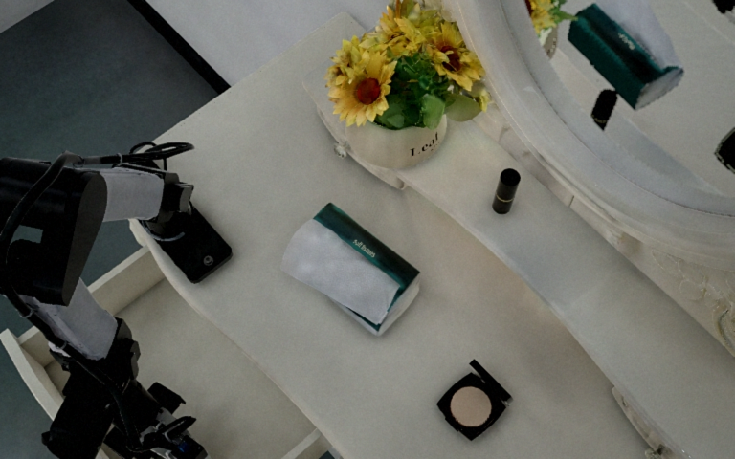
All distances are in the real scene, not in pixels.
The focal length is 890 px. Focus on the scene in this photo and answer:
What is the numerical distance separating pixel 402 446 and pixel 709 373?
370mm

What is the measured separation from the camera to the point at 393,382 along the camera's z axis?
111.4 cm

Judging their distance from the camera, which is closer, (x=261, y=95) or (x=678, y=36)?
(x=678, y=36)

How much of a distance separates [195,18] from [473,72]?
1139 millimetres

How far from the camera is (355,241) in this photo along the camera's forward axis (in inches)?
44.10

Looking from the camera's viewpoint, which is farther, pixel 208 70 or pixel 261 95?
pixel 208 70

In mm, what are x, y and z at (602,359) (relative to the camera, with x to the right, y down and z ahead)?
(273, 151, 1029)

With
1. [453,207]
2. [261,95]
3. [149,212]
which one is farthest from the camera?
[261,95]

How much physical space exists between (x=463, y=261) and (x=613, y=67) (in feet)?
1.203

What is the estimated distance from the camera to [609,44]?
0.899 metres

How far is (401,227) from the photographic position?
1.211 metres

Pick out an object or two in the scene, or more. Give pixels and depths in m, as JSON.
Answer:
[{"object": "sunflowers", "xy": [416, 62], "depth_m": 1.008}, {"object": "black lipstick", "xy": [510, 181], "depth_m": 1.047}, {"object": "black makeup compact", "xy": [465, 399], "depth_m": 1.092}]

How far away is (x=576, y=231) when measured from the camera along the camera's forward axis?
1102 millimetres

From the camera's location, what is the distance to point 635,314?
1.054 m

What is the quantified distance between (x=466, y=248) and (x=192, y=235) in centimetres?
36.9

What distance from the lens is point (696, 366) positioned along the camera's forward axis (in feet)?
3.363

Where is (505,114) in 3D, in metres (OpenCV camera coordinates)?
(0.168, -0.140, 1.076)

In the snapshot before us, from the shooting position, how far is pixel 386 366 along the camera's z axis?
112.3 centimetres
